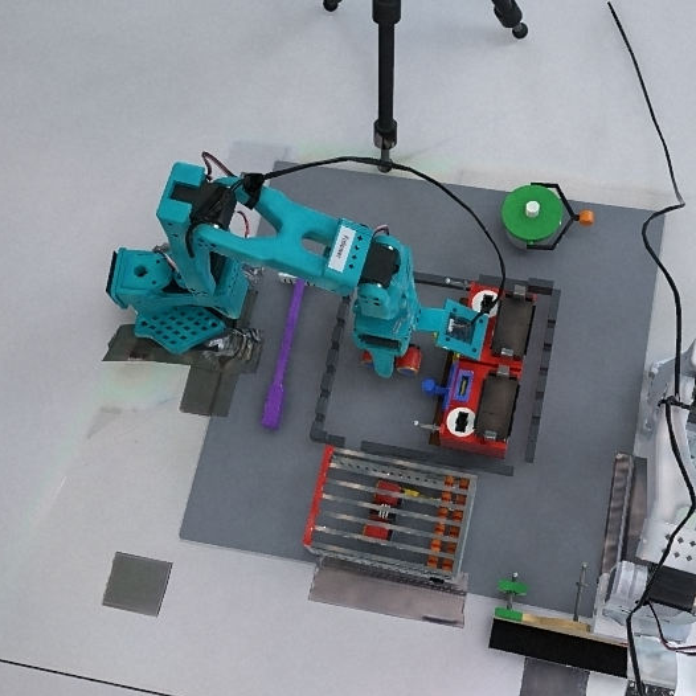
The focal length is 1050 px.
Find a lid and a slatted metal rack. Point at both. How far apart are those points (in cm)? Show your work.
Lid: at (545, 208), depth ≈ 100.6 cm
Slatted metal rack: at (432, 475), depth ≈ 95.3 cm
Gap in the image plane ≈ 27.6 cm
Depth gap = 100.6 - 95.3 = 5.3 cm
Total distance = √(gap in the image plane² + depth gap²) = √(27.6² + 5.3²) = 28.1 cm
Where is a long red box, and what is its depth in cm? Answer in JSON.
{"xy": [496, 387], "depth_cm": 95.3}
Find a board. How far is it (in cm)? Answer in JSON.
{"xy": [572, 642], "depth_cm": 90.8}
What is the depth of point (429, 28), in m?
1.125
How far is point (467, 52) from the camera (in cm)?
111.1
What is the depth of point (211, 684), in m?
0.944
